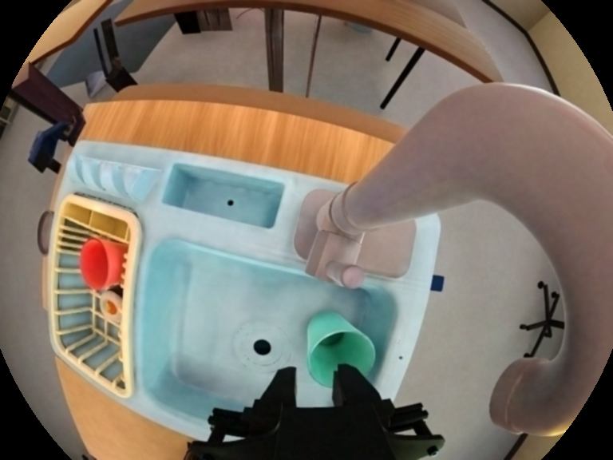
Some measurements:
Taking depth into account, the point at column 268, row 215 and the toy faucet spout near column 498, row 144 are 0.186 meters apart.
The distance of the yellow dish rack near column 129, row 226 from the green cup near column 322, row 364 is about 0.193 meters.
The distance from the camera to the toy faucet knob near column 328, row 259 comes out to 0.109 meters.
From the camera's viewpoint, the farther of the yellow dish rack near column 129, row 226 and the toy faucet spout near column 498, row 144 is the yellow dish rack.
The distance from the camera to the blue clamp near column 72, row 136 exceeds that to the green cup near column 322, row 364 by 0.049 meters.
The point at column 235, row 382 lies at roughly 0.196 meters from the camera.
Measured from the camera, the point at column 168, row 362 is 0.183 meters away.
The camera sees the point at column 86, row 144 at a depth of 0.149 meters.
